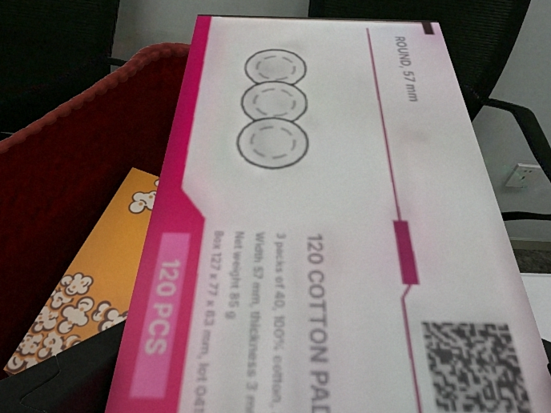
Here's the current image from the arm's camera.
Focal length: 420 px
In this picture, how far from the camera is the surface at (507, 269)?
0.085 m.
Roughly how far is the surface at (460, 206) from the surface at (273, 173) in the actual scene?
0.042 m.
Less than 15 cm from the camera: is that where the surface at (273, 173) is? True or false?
True.
